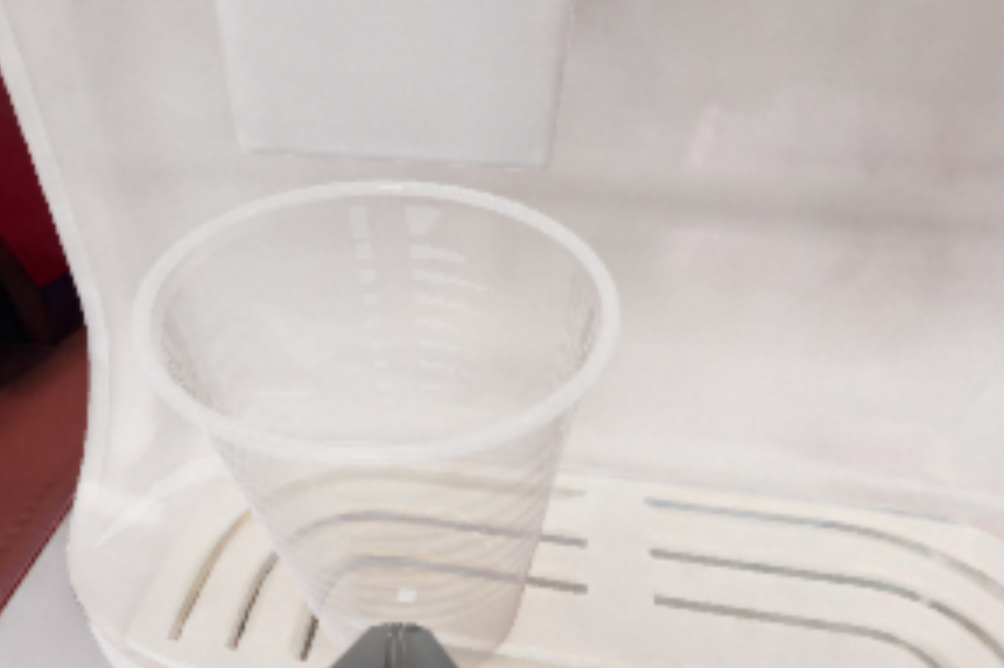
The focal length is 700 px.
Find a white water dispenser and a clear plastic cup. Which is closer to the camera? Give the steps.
White water dispenser: pixel (631, 543), depth ≈ 16.6 cm
Clear plastic cup: pixel (302, 344), depth ≈ 13.8 cm
Compare the depths: 13.8 < 16.6
Answer: clear plastic cup
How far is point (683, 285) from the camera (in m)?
0.17
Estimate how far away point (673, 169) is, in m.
0.14
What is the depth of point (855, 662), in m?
0.14
